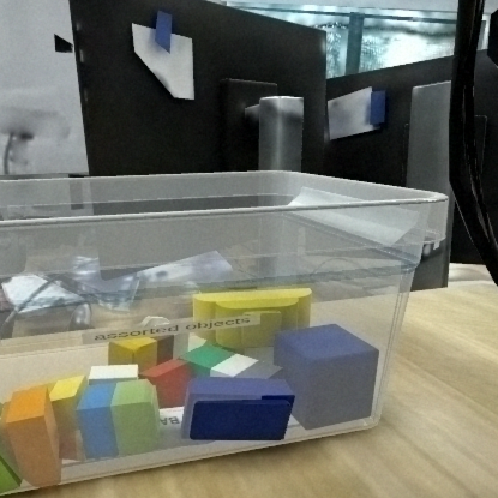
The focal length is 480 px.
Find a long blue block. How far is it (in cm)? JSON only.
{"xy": [223, 424], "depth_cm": 27.8}
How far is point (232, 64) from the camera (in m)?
0.666
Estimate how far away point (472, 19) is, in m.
0.152
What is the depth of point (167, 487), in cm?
26.9
